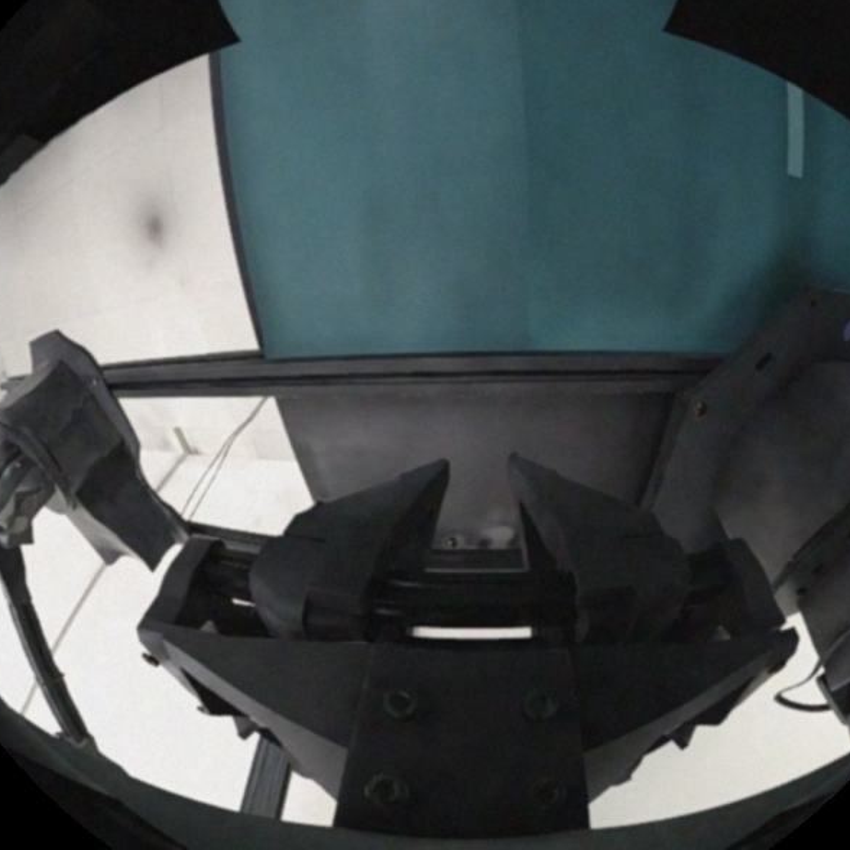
The left/right gap between the gripper fingers and the spot at pixel x=227, y=373 measures 132 millimeters to the left.
Aligning the claw with the spot at pixel x=314, y=240 in the gripper's frame takes 77 millimeters to the left and 88 millimeters up.
The lateral move that lines the hand up with the spot at pixel x=467, y=135 is 7 millimeters to the left.
Along the gripper's pointing direction, the spot at pixel x=227, y=373 lies ahead of the fingertips by 34 millimeters.
